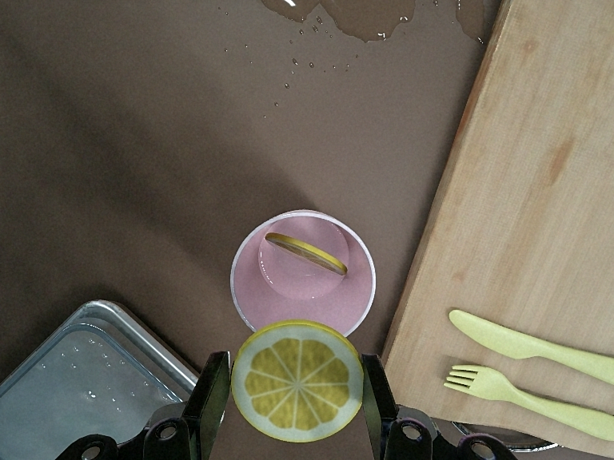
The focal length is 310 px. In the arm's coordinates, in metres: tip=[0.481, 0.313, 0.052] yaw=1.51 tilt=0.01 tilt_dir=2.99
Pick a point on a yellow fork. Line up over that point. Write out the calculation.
Yellow fork: at (584, 418)
Where the gripper would land: (301, 298)
Gap right in the picture ≈ 0.225 m
Gap up in the picture ≈ -0.108 m
Picture right, in the arm's axes = (cos(yaw), sin(yaw)) = (cos(1.51), sin(1.51)) = (0.061, 0.998)
Picture up, in the arm's axes = (-sin(yaw), cos(yaw)) = (-0.998, 0.061)
Move = gap right · picture right + gap up · picture up = 0.225 · (0.061, 0.998) + (-0.108) · (-0.998, 0.061) = (0.122, 0.218) m
Target = tip + move = (0.481, 0.313) + (0.122, 0.218) = (0.603, 0.531) m
Distance to move = √(0.122² + 0.218²) = 0.250 m
Already lined up (within 0.02 m)? 0.250 ≥ 0.02, so no
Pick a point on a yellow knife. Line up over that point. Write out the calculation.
Yellow knife: at (588, 366)
Where the gripper would land: (301, 298)
Gap right in the picture ≈ 0.221 m
Gap up in the picture ≈ -0.062 m
Picture right, in the arm's axes = (cos(yaw), sin(yaw)) = (cos(1.51), sin(1.51)) = (0.061, 0.998)
Picture up, in the arm's axes = (-sin(yaw), cos(yaw)) = (-0.998, 0.061)
Move = gap right · picture right + gap up · picture up = 0.221 · (0.061, 0.998) + (-0.062) · (-0.998, 0.061) = (0.075, 0.217) m
Target = tip + move = (0.481, 0.313) + (0.075, 0.217) = (0.556, 0.530) m
Distance to move = √(0.075² + 0.217²) = 0.230 m
Already lined up (within 0.02 m)? 0.230 ≥ 0.02, so no
